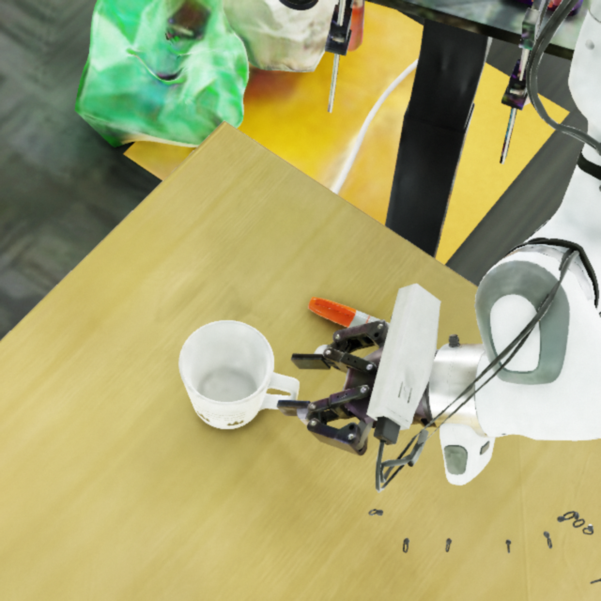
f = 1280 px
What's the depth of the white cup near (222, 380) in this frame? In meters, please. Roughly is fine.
1.4 m

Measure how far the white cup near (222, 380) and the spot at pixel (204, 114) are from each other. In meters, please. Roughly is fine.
0.9 m

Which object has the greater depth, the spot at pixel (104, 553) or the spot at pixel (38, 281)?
the spot at pixel (38, 281)

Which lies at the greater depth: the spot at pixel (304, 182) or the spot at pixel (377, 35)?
the spot at pixel (377, 35)

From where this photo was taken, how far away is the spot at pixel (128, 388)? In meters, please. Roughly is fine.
1.4 m

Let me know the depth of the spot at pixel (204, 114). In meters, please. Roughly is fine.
2.2 m

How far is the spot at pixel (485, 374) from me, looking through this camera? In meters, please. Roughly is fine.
1.2 m

